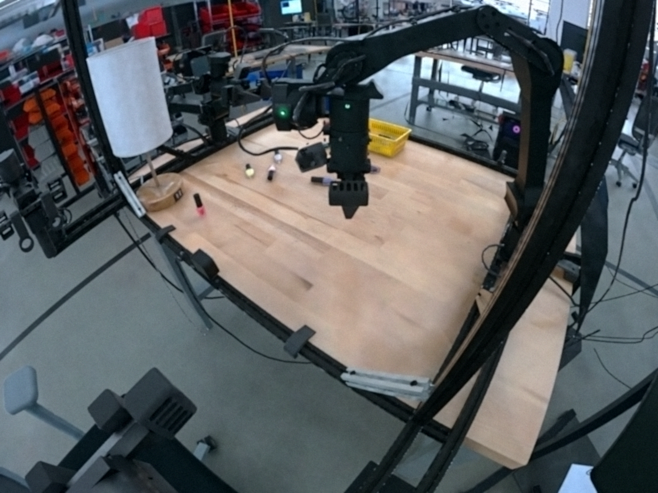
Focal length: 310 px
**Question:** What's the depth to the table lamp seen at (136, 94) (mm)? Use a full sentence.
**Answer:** The z-distance from the camera to the table lamp seen at (136, 94) is 498 millimetres.

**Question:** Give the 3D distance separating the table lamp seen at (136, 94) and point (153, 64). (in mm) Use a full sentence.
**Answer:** Point (153, 64) lies at a distance from the table lamp seen at (136, 94) of about 75 millimetres.

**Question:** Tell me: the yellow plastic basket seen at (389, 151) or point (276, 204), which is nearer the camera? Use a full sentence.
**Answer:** For the yellow plastic basket seen at (389, 151) versus point (276, 204), closer to the camera is point (276, 204).

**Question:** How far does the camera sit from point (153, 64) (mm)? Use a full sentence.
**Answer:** Point (153, 64) lies at roughly 503 millimetres from the camera.

